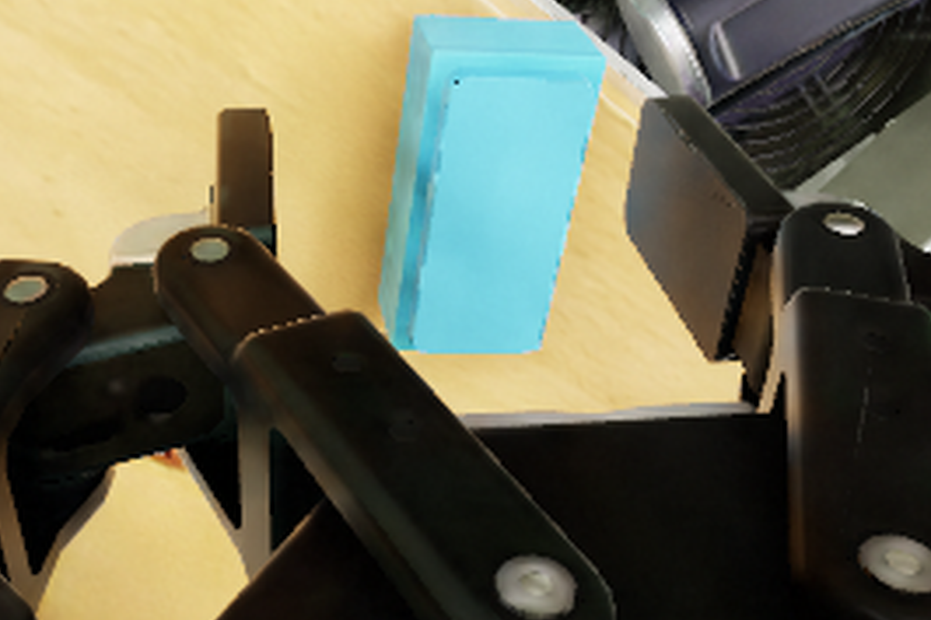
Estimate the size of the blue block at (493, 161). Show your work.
True size ≈ 6.5 cm
Edges: (469, 353), (512, 18)
Size in the image = sqrt((512 - 469)^2 + (353 - 18)^2) = 338 px
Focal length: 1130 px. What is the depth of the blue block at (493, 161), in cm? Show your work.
Depth = focal length * true size / size in the image = 1130 * 6.5 / 338 = 21.7 cm
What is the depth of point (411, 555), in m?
0.08
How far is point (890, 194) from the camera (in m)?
0.40
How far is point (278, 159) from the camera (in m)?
0.23
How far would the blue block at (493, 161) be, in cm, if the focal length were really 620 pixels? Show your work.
Depth = focal length * true size / size in the image = 620 * 6.5 / 338 = 11.9 cm
